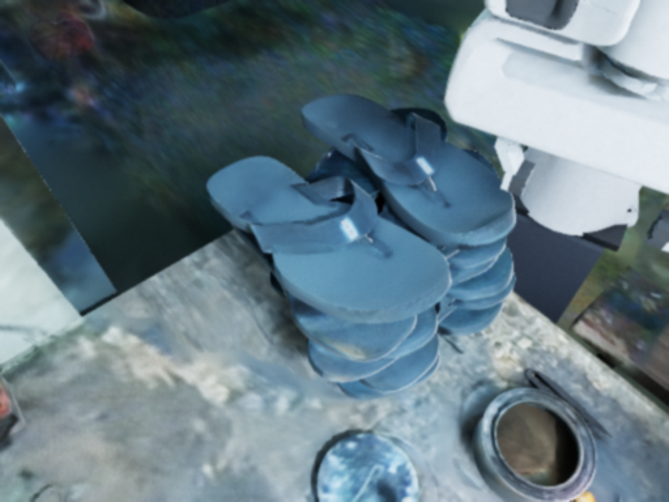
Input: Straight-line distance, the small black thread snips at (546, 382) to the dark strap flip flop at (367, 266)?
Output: It's about 281 mm.
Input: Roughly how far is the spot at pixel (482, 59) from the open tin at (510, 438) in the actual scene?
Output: About 409 mm apart.
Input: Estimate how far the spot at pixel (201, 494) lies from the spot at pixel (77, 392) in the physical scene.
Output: They're about 190 mm apart.
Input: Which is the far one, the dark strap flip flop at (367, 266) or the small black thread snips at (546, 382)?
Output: The small black thread snips, I'd say.
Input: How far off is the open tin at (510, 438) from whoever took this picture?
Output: That's 537 mm.
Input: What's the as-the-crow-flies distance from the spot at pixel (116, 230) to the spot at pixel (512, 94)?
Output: Around 1519 mm.
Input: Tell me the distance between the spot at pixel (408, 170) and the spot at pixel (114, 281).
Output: Around 1214 mm.
